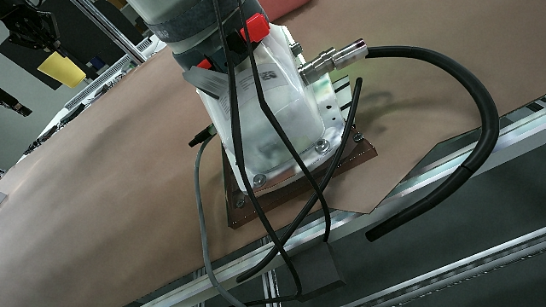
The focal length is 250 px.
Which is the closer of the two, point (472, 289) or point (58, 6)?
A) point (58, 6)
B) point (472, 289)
B) point (472, 289)
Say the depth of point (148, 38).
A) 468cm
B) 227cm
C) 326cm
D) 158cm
D) 158cm
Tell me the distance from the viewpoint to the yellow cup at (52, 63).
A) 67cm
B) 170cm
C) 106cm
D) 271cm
A) 67cm
